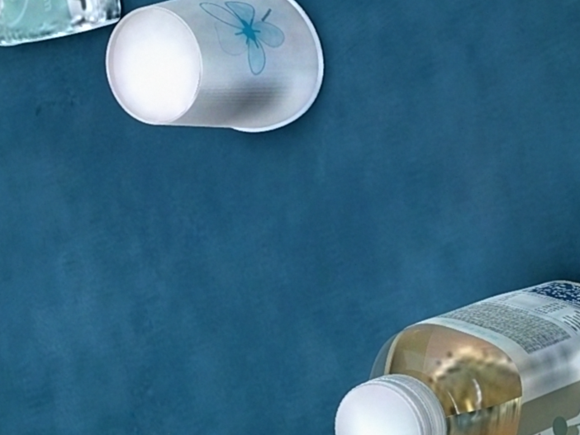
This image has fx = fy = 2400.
Q: distance between the drink bottle at (513, 395) and the spot at pixel (254, 127)? Roughly is fine. 25 centimetres.
The drink bottle at (513, 395) — depth? Roughly is fine. 93 centimetres.
The spot at pixel (347, 139) from the spot at pixel (222, 353), distance? Roughly is fine. 13 centimetres.
